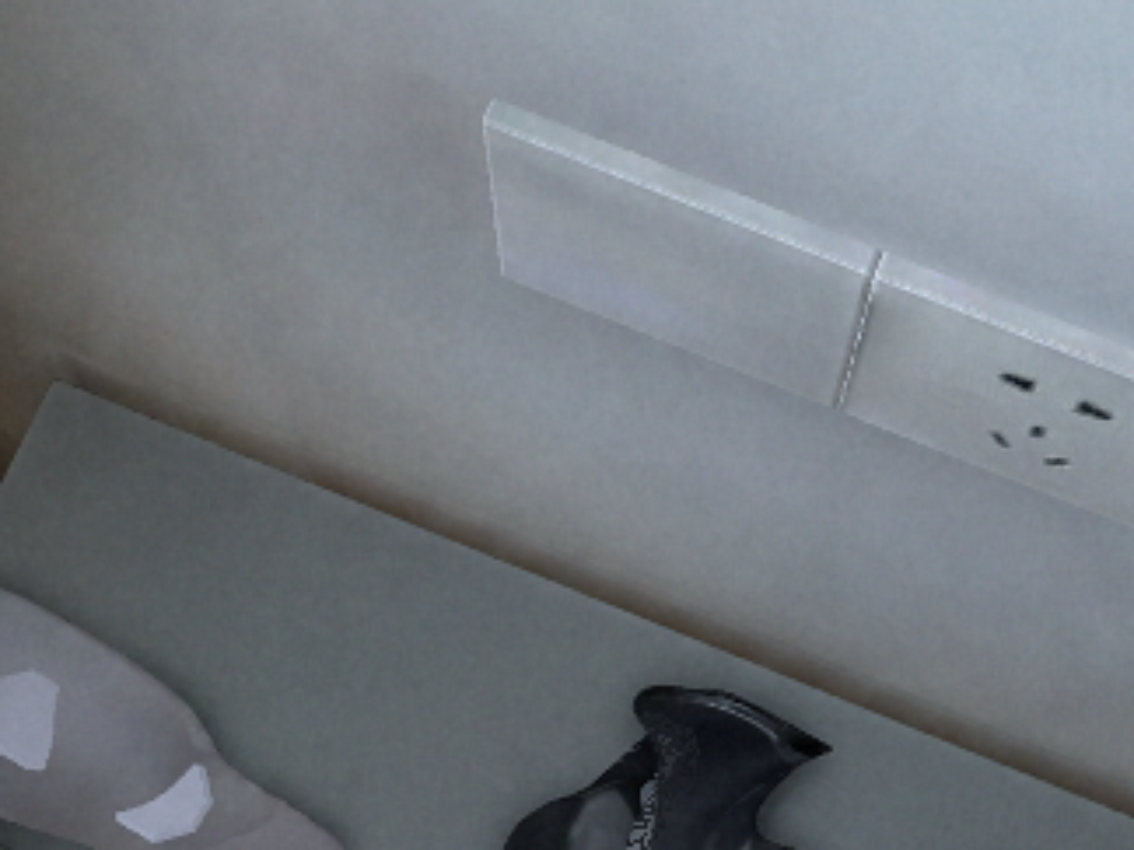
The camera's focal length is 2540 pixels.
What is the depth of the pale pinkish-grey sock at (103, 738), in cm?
76.6
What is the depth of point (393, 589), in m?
0.81
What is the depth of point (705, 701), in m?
0.79
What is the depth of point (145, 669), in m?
0.79
